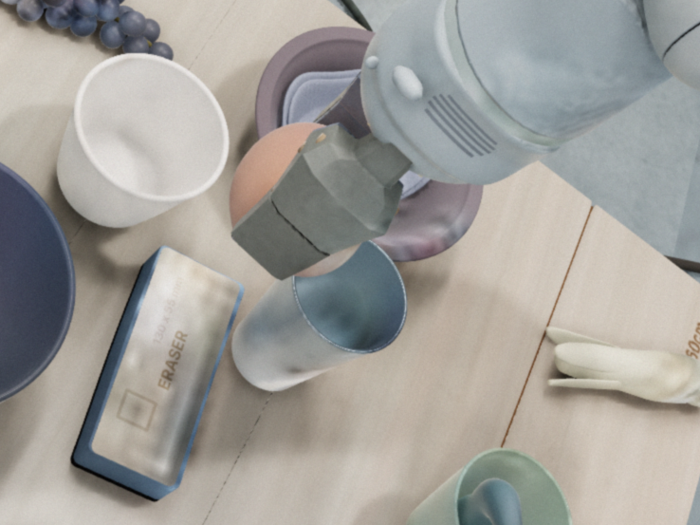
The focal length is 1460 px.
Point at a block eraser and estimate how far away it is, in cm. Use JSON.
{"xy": [151, 341], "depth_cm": 80.5}
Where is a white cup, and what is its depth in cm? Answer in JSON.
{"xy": [161, 153], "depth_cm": 88.4}
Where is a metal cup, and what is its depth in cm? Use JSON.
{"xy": [277, 332], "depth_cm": 80.2}
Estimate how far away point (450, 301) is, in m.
0.958
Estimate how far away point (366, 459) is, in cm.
87.5
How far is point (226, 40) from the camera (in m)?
0.964
